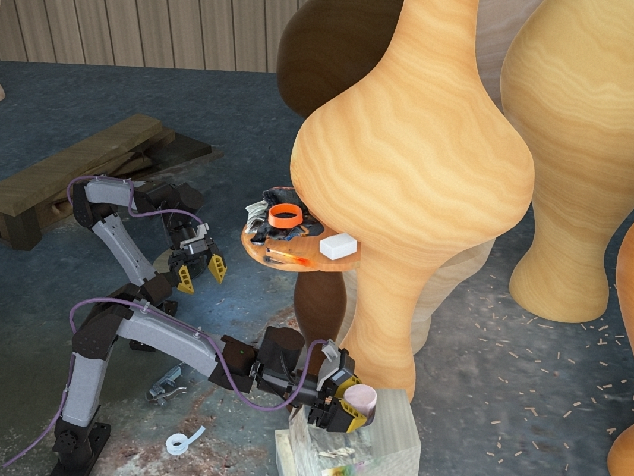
Could you estimate how far the white box at pixel x=349, y=244 is from the camera, in centimeters? Roughly is fine. Reply in plain English.
Answer:
Roughly 118 cm from the viewpoint.
Check: the large wooden vessel at pixel x=412, y=137 nearer than 200 cm to camera? Yes or no?
Answer:
Yes.
What's the depth of the orange ring at pixel x=289, y=224 in this frame, in centimeters? Roughly is fine. Reply in plain English.
Answer:
Roughly 121 cm from the viewpoint.
